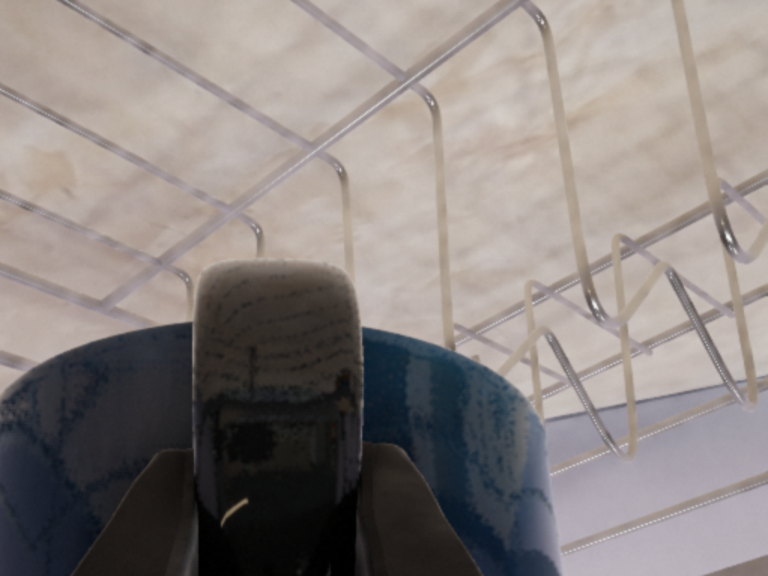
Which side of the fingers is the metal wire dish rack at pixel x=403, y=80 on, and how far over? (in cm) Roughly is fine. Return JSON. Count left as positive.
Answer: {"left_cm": -3}
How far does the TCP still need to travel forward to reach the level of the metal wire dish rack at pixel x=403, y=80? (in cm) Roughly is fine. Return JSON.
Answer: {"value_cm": 15}
